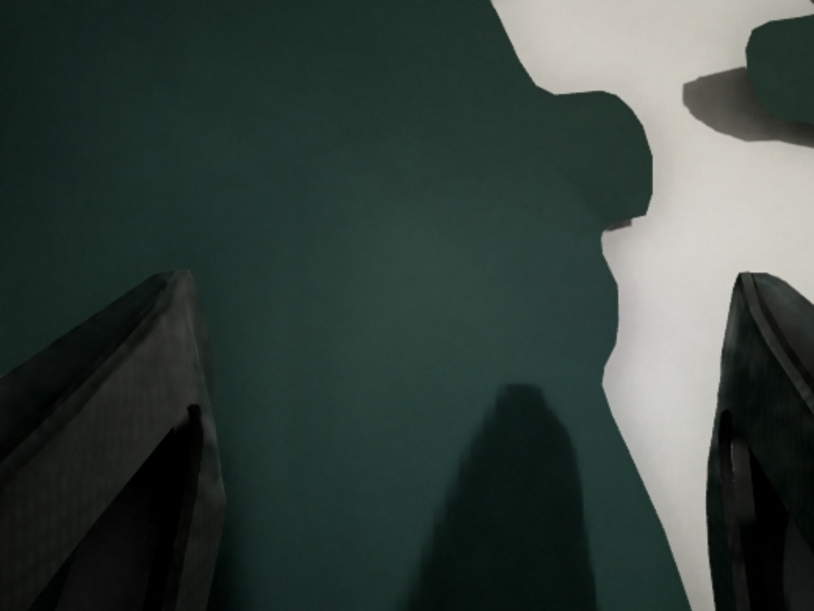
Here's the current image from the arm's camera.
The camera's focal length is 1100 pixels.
**Question:** how much further does the gripper need to advance to be level with the spot at pixel (207, 201)
(in inches)
**Answer:** Around 1.6 inches forward.

**Question:** Sideways move to line up with the spot at pixel (46, 69), please. (in inches)
**Answer:** Should be 2.2 inches to the left.

**Question:** Compute the distance along the gripper's forward axis from the finger tips to the spot at pixel (46, 69). (in inches)
**Answer:** Close to 2.2 inches.

**Question:** To center the gripper on the spot at pixel (207, 201), go left or right?
**Answer:** Left, no doubt.

**Question:** Would the hand remain short of the spot at pixel (598, 174) following a 1 inch forward move along its axis?
**Answer:** Yep

**Question:** hmm, the spot at pixel (598, 174)... left of my hand or right?
**Answer:** It's right for the spot at pixel (598, 174).

